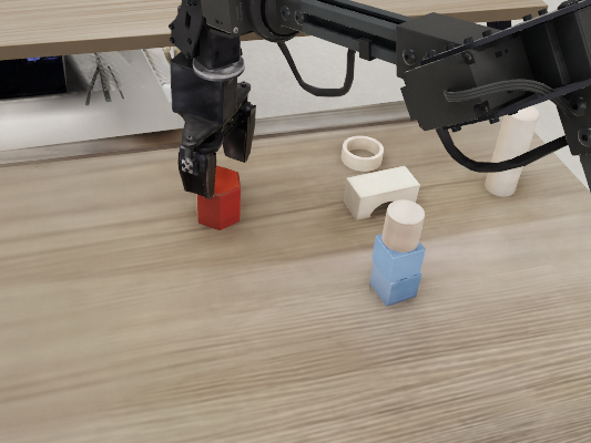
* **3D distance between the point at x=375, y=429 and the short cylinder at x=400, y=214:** 15.8 cm.
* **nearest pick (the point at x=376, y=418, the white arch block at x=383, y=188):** The point at x=376, y=418.
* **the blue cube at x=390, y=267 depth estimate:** 59.9 cm.
